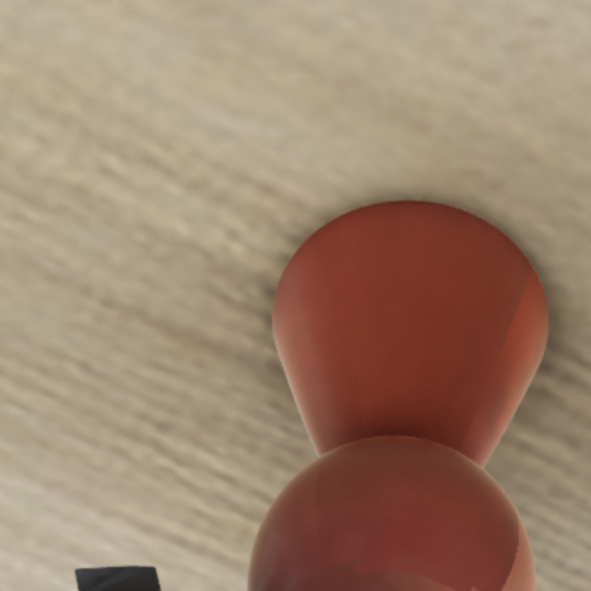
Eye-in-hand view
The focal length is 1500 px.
Is point (552, 547) farther from the camera than point (475, 241)? -> Yes
Is point (360, 400) farther from the camera than point (176, 298)? -> No
what is distance of point (590, 65) to the camera -> I'd say 193mm.
What's the depth of point (111, 6) in this frame? -> Its depth is about 196mm.
